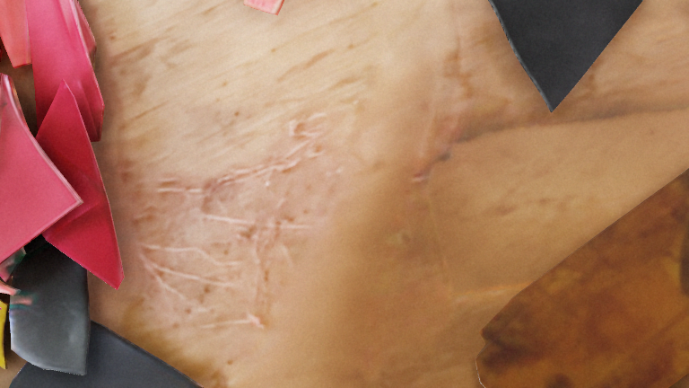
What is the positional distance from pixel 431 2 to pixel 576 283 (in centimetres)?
12.2

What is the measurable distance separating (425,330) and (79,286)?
0.441 ft

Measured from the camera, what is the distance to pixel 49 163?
197 millimetres

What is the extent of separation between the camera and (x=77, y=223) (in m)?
0.206

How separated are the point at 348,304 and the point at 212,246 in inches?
2.28

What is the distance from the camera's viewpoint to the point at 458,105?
0.214 meters

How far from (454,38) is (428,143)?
0.042 meters

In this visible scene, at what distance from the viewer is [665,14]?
213 millimetres

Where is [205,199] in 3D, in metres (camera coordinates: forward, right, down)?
(0.216, -0.055, 0.002)

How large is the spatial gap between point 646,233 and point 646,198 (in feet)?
0.044

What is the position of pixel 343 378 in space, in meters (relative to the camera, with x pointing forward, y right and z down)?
(0.212, -0.001, 0.071)

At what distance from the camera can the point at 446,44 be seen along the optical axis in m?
0.215

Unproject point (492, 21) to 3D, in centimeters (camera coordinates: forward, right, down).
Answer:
(21.5, 5.8, -6.8)

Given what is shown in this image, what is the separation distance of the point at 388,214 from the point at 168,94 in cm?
9.9

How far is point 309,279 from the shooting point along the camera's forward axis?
0.702ft

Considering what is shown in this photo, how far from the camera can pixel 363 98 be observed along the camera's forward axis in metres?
0.216

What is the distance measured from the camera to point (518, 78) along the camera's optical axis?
0.701 ft

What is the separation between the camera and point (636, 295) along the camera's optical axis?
20.6cm
